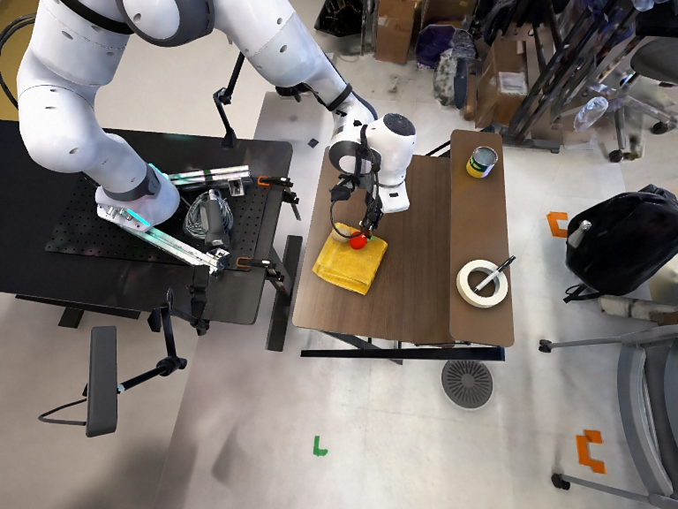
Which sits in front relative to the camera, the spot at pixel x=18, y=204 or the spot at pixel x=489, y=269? The spot at pixel x=489, y=269.
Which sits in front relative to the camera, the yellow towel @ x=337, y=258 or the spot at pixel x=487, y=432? The yellow towel @ x=337, y=258.
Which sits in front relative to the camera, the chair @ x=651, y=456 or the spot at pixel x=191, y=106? The chair @ x=651, y=456.
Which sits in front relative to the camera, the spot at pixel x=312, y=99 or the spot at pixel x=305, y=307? The spot at pixel x=305, y=307.
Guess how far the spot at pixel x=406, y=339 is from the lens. 88.6 centimeters.
